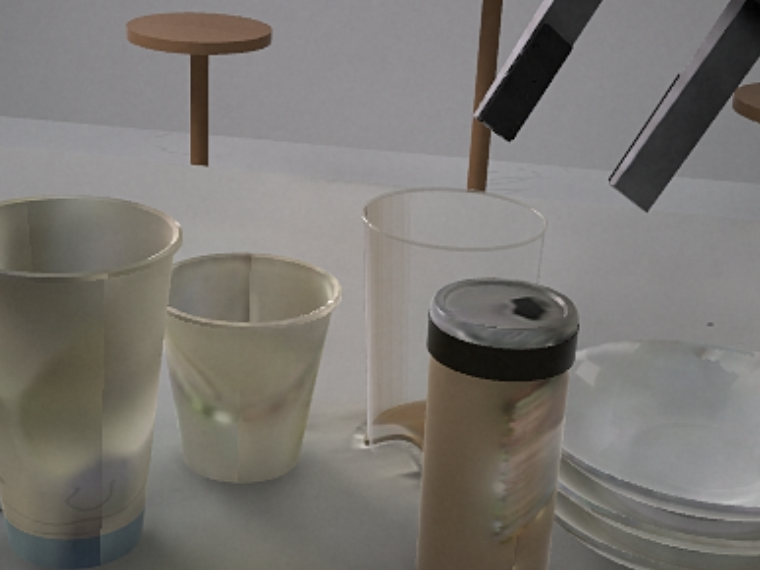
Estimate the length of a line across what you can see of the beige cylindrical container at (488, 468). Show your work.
True span ≈ 5.3 cm
Edge pixels: (422, 480), (555, 493)
Apparent span = √((555 - 422)² + (493 - 480)²) = 134 px
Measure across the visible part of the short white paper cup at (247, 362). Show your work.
True span ≈ 11.1 cm
Edge pixels: (233, 481), (260, 253)
Apparent span = √((260 - 233)² + (481 - 253)²) = 230 px
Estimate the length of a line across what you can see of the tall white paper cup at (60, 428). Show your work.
True span ≈ 15.5 cm
Edge pixels: (60, 195), (60, 569)
Apparent span = 569 - 195 = 374 px
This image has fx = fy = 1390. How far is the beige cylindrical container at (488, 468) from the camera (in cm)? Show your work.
Distance = focal length · true span / apparent span = 1390 · 5.3 / 134 = 55.0 cm
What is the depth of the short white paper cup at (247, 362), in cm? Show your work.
Distance = focal length · true span / apparent span = 1390 · 11.1 / 230 = 67.1 cm
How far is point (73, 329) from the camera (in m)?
0.52
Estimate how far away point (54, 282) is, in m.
0.50
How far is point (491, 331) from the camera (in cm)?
50.7
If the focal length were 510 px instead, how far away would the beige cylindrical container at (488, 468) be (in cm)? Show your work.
Distance = focal length · true span / apparent span = 510 · 5.3 / 134 = 20.2 cm
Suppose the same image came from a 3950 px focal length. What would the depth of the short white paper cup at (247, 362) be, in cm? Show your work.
Distance = focal length · true span / apparent span = 3950 · 11.1 / 230 = 190.6 cm
